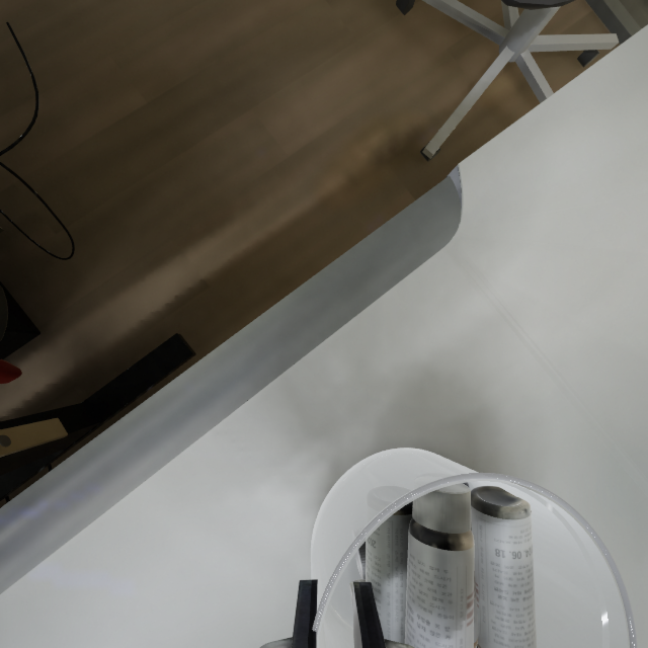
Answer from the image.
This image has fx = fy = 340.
Q1. Please give the three-axis offset from the jaws to pixel [546, 131]. (Unit: m)
A1. 0.138 m to the right / 0.240 m up / 0.064 m forward

Q2. Pixel [616, 135]: still ahead of the fingertips after they advance 0.04 m in the direction they face? Reply YES or NO.
A2. YES

Q3. How far across, left or right, is pixel [616, 135] from the jaws (m)?
A3. 0.188 m to the right

Q4. Distance of pixel [347, 366] from the lens (m)?
A4. roughly 0.189 m

Q5. Give the lateral move that would center the gripper on pixel [347, 366]. (Unit: m)
A5. 0.009 m to the right

